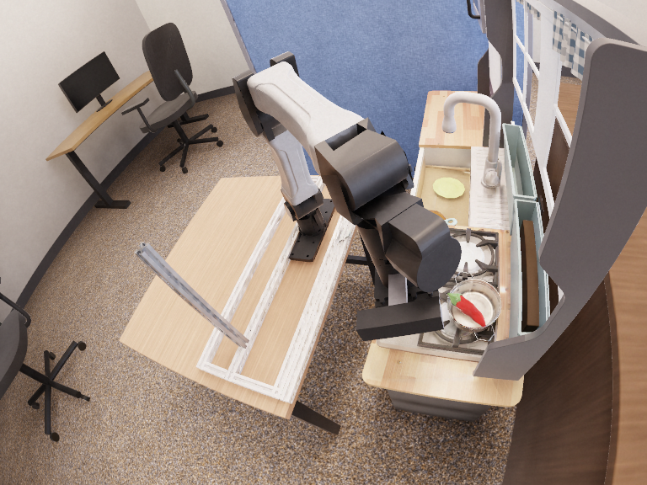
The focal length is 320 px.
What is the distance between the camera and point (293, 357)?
58.1 centimetres

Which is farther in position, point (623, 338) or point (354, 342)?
point (354, 342)

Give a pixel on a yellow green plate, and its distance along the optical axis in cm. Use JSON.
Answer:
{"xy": [446, 188], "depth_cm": 90.0}

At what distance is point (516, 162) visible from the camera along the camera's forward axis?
654 mm

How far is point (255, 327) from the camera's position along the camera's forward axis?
649 mm

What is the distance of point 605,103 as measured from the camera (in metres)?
0.112

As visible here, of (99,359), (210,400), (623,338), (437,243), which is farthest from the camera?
(99,359)

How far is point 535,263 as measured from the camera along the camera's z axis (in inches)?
16.94

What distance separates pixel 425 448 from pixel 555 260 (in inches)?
34.99

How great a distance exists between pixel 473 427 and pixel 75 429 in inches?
73.11

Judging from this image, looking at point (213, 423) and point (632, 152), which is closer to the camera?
point (632, 152)

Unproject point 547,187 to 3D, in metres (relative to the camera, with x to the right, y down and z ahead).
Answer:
(0.339, -0.084, 0.401)

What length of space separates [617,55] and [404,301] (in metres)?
0.290

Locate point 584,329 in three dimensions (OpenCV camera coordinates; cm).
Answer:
(49.7, 16.6, 45.6)

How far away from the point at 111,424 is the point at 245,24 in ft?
6.354

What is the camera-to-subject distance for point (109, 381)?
128.9 cm

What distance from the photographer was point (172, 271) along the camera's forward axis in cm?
43.8

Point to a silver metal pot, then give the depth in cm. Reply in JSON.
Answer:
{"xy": [489, 303], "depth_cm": 52.4}

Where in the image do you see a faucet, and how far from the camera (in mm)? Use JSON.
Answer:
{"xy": [462, 97], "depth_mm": 604}

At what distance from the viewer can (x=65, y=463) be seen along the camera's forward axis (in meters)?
1.004

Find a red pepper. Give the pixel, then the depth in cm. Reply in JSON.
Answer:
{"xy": [465, 307], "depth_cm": 50.5}
